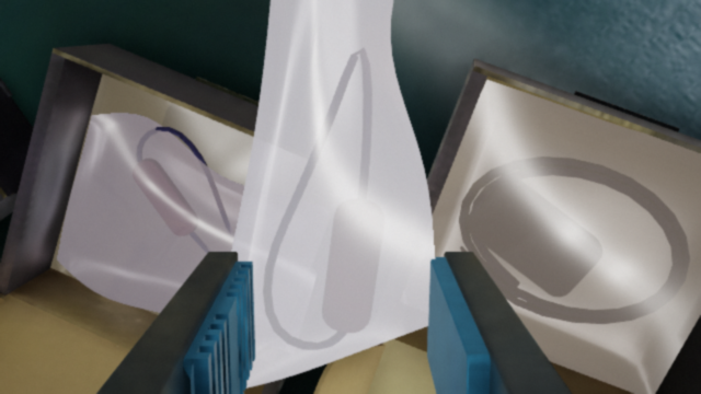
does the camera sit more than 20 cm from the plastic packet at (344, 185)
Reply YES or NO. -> NO.
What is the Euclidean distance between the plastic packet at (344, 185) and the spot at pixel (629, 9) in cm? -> Approximately 13.7 cm.
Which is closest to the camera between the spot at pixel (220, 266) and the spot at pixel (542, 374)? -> The spot at pixel (542, 374).
